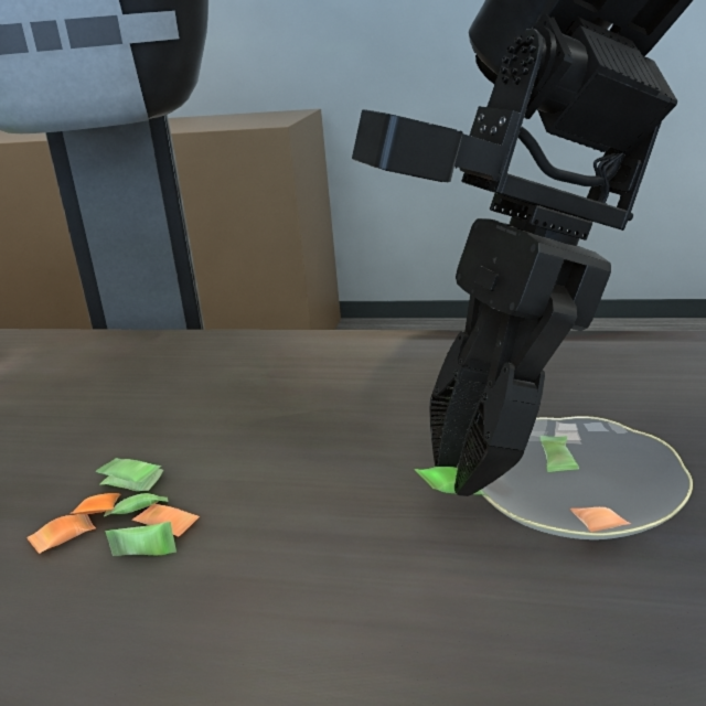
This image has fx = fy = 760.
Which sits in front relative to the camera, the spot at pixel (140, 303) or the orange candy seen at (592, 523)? the orange candy seen at (592, 523)
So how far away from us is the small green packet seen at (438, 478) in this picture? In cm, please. roughly 49.6 centimetres
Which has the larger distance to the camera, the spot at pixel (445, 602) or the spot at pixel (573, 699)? the spot at pixel (445, 602)
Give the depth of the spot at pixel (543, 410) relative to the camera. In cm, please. roughly 69.3 centimetres
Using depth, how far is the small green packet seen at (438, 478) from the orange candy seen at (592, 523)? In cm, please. roughly 11.1 centimetres
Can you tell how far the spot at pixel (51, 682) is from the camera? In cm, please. roughly 44.7 centimetres
